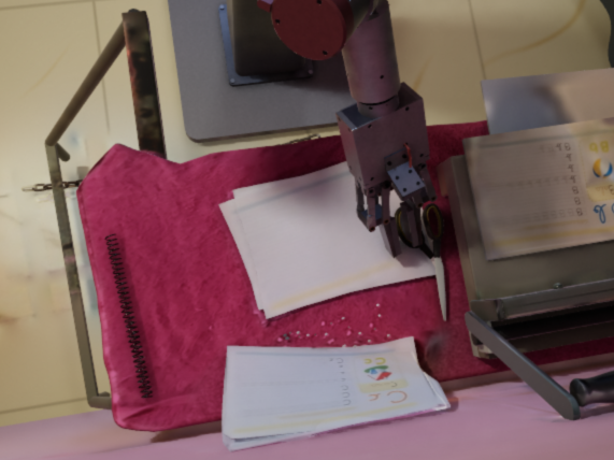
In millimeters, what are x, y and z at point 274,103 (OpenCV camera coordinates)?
(-74, -289, 1560)

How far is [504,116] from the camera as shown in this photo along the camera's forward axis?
89.1 cm

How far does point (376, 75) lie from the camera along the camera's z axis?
64.0 centimetres

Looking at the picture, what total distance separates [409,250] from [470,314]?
0.397 feet

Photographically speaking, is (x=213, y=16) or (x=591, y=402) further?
(x=213, y=16)

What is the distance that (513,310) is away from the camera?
0.729 metres

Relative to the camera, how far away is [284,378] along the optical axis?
0.776 metres

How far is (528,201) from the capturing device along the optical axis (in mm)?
820

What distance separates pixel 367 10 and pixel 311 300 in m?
0.388

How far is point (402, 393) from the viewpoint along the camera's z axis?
735mm

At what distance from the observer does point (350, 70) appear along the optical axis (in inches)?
25.50

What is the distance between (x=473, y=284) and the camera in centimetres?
81.0

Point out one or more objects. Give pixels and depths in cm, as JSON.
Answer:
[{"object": "grey machine", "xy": [608, 287], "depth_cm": 74.2}]

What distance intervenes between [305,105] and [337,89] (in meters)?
0.083

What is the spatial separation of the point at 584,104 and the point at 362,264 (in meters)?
0.370

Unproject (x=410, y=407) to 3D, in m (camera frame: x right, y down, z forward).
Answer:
(0.107, 0.184, 0.707)

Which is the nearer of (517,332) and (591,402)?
(591,402)

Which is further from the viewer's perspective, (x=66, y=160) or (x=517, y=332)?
(x=66, y=160)
